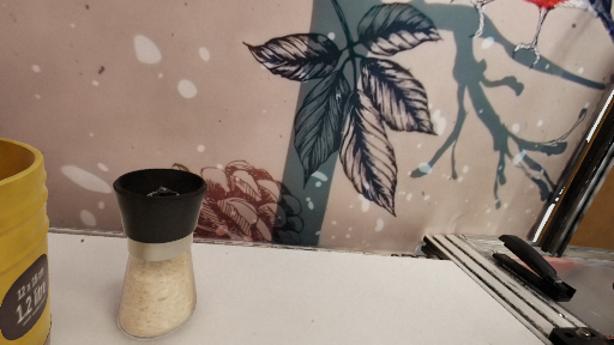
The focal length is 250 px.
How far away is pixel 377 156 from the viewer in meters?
0.418

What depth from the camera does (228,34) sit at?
1.046 ft

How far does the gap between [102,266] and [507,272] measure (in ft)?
1.887

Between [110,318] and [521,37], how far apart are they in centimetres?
63.8

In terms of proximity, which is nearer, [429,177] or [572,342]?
[572,342]

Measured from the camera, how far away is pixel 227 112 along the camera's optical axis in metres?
0.352

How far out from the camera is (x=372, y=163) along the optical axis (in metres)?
0.422

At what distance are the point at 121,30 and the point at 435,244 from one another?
586mm

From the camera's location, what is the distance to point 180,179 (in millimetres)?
219

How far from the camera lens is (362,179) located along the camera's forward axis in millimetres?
429

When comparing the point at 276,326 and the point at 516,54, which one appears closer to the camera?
the point at 276,326

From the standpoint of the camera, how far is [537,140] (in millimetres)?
473

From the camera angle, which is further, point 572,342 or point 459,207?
point 459,207

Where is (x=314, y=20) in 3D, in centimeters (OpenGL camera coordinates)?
(1.0, 20.2, -33.0)

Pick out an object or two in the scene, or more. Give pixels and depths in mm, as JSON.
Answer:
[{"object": "clear shaker", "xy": [157, 308], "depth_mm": 195}]

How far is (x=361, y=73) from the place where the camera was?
1.198 feet

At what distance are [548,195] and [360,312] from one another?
0.534m

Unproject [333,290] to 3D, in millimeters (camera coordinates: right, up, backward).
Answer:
(33, -143, -299)
